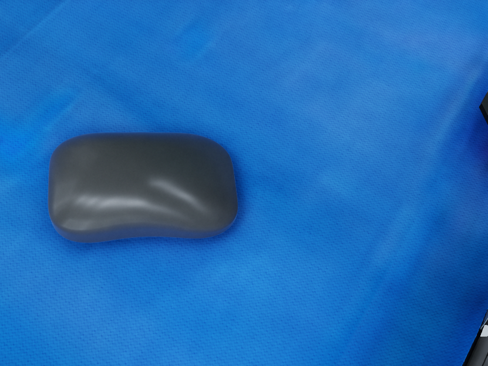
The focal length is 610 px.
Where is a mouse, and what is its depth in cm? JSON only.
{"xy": [123, 205], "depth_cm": 31.8}
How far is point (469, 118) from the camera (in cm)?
39.2
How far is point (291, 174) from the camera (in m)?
0.368
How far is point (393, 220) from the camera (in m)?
0.355
